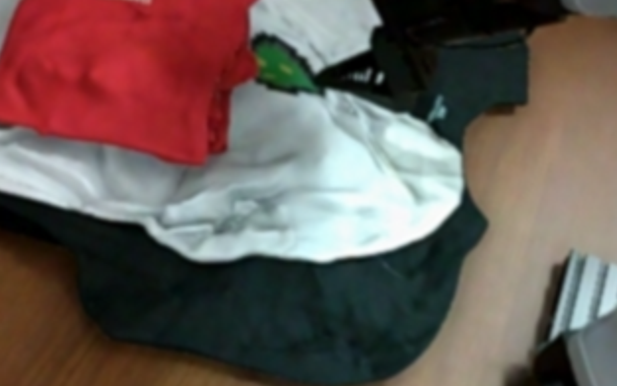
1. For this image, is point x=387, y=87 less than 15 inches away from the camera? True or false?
false
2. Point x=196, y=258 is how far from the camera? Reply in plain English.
26.6 inches from the camera.
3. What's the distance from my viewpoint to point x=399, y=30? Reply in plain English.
Maybe 24.7 inches.
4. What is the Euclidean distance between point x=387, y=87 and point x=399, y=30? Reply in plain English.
Somewhere around 2.5 inches.
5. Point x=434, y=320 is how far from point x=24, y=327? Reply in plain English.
Looks like 12.1 inches.
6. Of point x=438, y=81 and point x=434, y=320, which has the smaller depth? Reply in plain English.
Should be point x=434, y=320.
